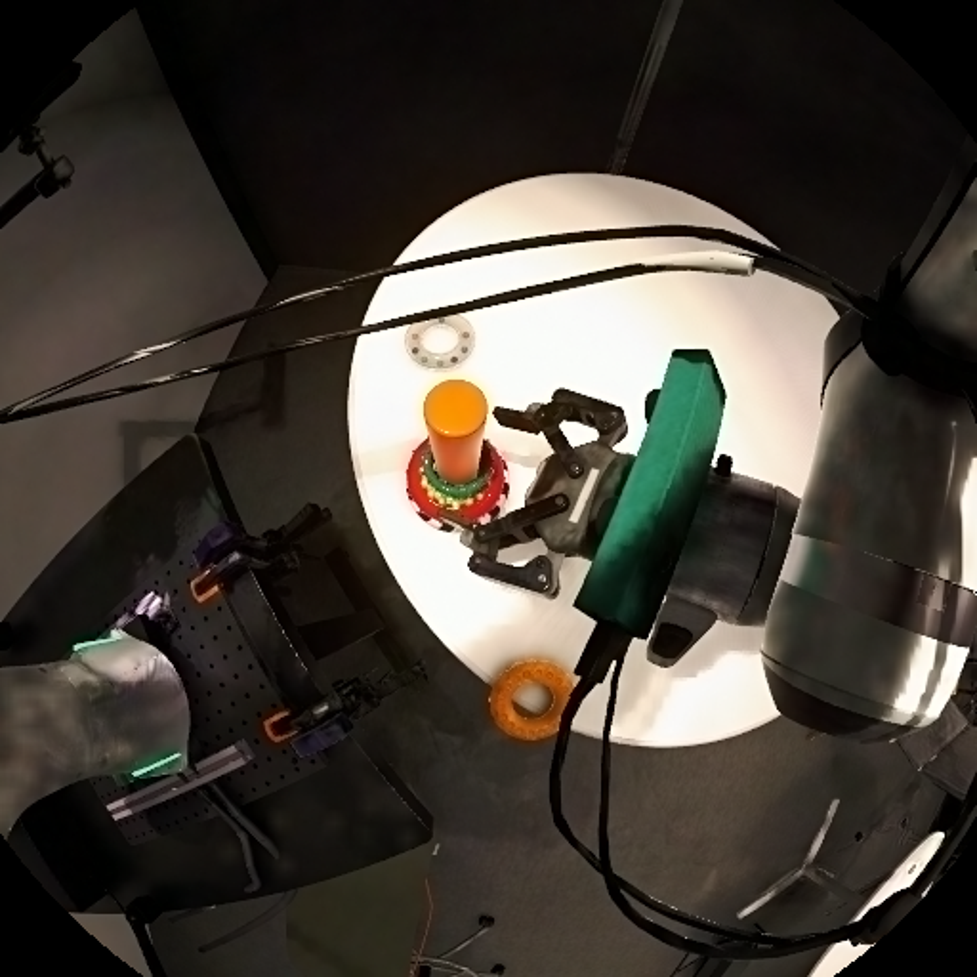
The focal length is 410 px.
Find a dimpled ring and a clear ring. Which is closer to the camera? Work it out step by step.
Dimpled ring: at (500, 714), depth ≈ 36.4 cm
Clear ring: at (460, 348), depth ≈ 44.6 cm
Compare the depths: 36.4 < 44.6
Closer to the camera: dimpled ring
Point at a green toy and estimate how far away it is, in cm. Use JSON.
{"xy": [481, 478], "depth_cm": 34.8}
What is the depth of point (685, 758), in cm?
132.0
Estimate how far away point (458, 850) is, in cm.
119.3
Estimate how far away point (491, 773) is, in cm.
128.7
